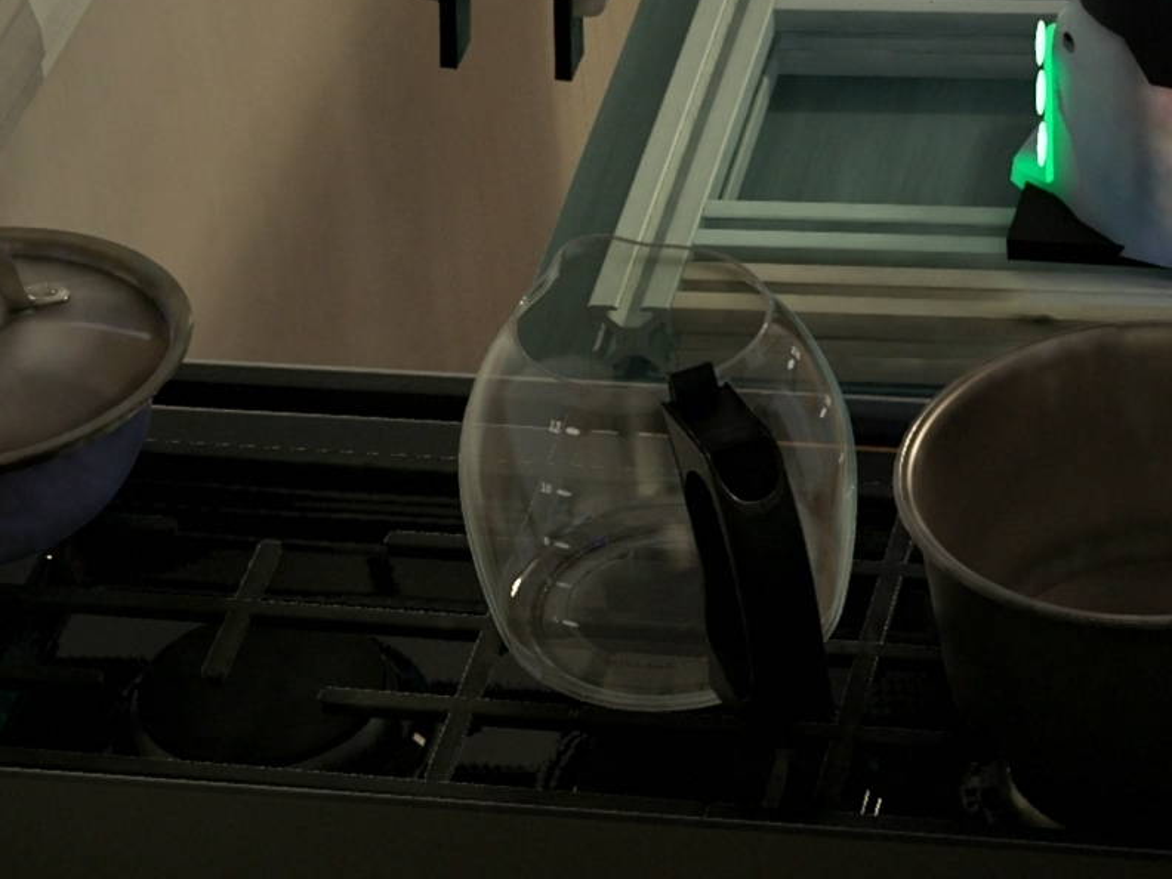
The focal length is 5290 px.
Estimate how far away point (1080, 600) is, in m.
2.036
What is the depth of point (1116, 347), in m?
2.017
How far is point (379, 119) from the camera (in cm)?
319.4
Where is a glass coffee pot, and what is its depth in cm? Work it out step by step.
Position in the image: (598, 460)
Endpoints: (630, 710), (687, 245)
Span in pixels = √((687 − 630)² + (710 − 245)²) = 468 px
True span ≈ 18.0 cm
Distance from the camera = focal length × true span / span in pixels = 5290 × 18.0 / 468 = 203.5 cm
